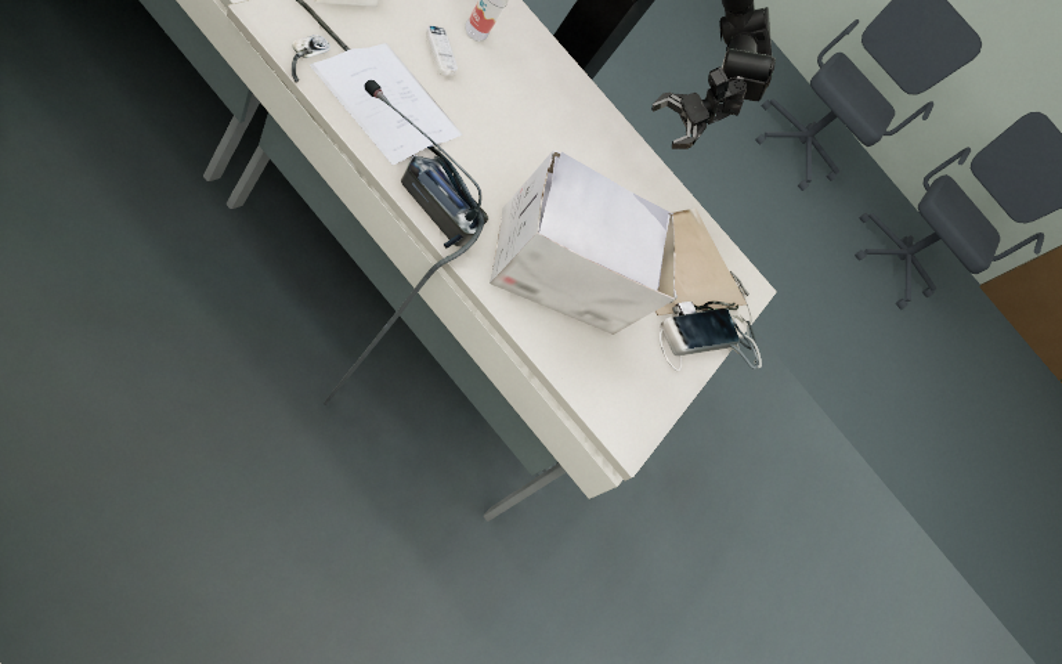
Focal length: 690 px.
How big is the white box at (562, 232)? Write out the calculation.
Physical size ≈ 41.7 cm
Edges: (502, 208), (674, 279)
Size in the image = √((674 − 502)² + (279 − 208)²) = 186 px
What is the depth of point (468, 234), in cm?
144.7
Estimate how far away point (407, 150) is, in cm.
151.9
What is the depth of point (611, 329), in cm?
158.0
